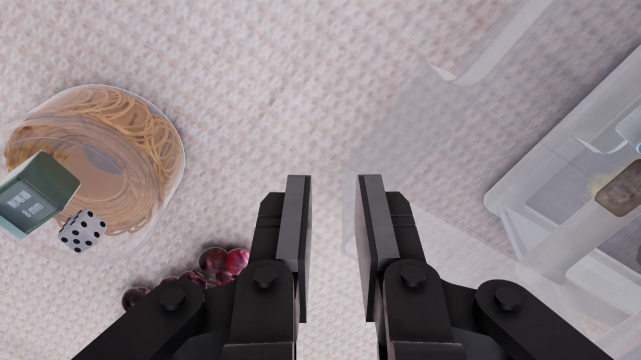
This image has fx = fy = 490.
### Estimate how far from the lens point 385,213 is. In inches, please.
~4.9 inches

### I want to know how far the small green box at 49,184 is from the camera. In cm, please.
~21.3 centimetres

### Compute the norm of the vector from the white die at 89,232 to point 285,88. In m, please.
~0.126 metres

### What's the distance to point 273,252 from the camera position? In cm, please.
~11.7 centimetres

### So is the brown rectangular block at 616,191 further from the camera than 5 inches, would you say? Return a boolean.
True

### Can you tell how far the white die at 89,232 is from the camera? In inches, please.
~9.1 inches

